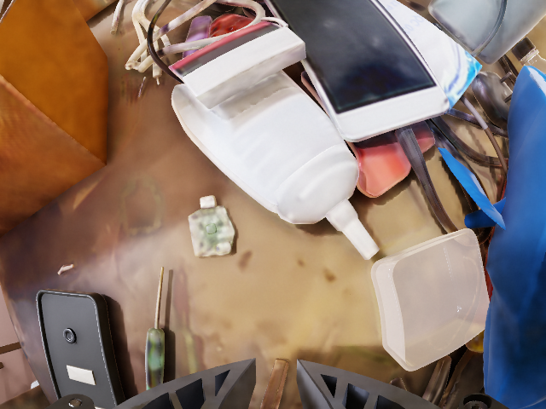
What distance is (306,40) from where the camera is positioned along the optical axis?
12.8cm

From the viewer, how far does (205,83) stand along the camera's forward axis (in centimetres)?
9.5

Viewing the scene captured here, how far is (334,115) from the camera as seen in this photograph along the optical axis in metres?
0.119

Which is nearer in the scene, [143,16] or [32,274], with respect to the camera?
[32,274]

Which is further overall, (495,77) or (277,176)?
(495,77)

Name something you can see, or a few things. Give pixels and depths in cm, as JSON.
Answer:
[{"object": "white squeeze bottle", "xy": [247, 78], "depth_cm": 10.6}, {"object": "small green circuit board", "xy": [206, 242], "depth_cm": 11.9}, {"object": "small green screwdriver", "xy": [151, 360], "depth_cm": 9.8}, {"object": "small clear plastic container", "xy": [417, 300], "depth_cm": 11.9}]

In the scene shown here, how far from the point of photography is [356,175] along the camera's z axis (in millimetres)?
105

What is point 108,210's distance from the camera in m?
0.122

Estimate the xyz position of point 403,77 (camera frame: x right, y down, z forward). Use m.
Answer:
(0.072, -0.071, 0.117)

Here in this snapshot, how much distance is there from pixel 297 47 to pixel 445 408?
0.715ft

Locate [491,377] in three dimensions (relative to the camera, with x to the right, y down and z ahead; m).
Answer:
(0.089, 0.071, 0.060)

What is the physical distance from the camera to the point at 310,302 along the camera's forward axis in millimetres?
119

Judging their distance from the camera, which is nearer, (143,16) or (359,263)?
(359,263)

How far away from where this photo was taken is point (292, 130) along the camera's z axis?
0.110 metres

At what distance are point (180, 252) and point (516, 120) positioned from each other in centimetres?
20.8

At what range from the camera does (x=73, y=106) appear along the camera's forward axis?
9.0 cm

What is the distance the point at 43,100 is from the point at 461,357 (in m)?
0.259

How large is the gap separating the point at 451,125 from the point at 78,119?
0.231m
